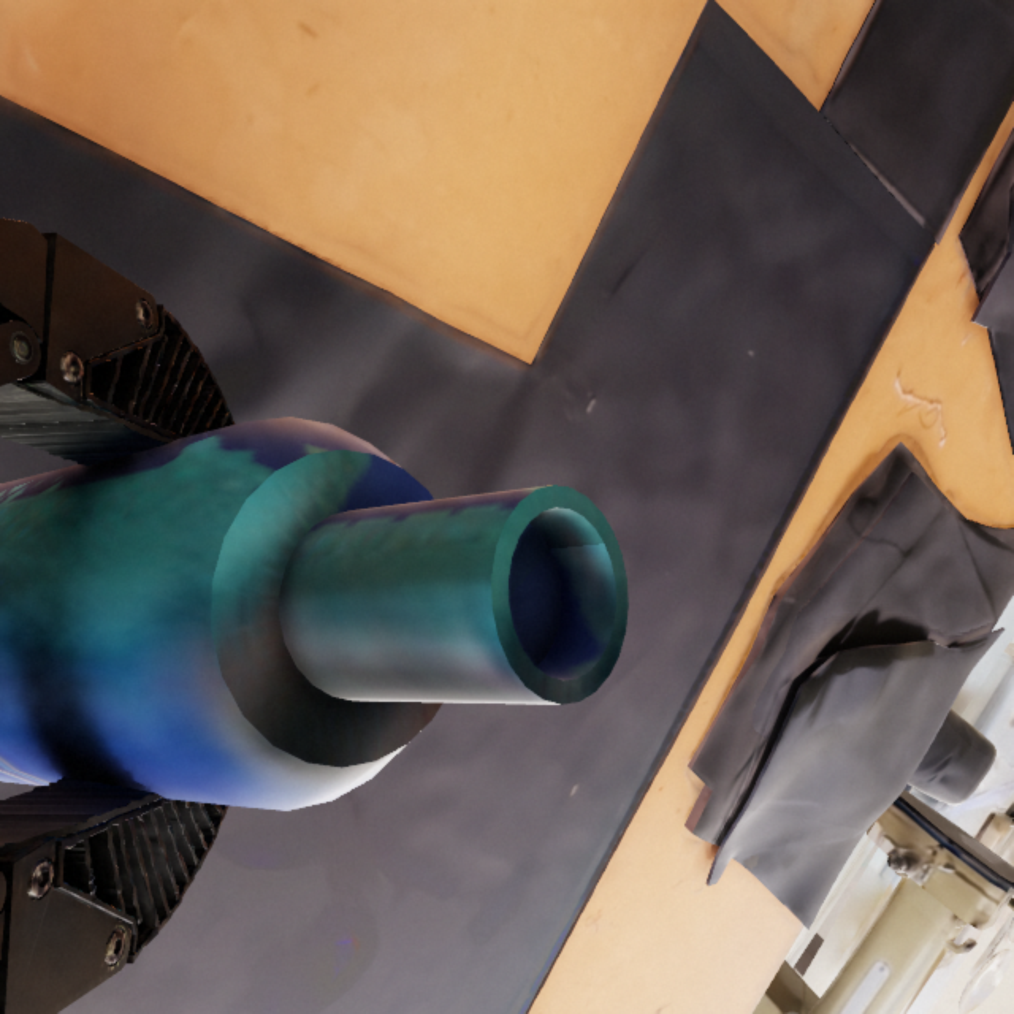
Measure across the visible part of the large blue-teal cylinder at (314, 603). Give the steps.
True size ≈ 6.6 cm
Opposite edges: (314, 421), (314, 804)
Size in the image = 804 − 421 = 383 px
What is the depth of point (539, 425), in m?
0.409
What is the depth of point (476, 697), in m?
0.108
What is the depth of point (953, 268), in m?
0.529
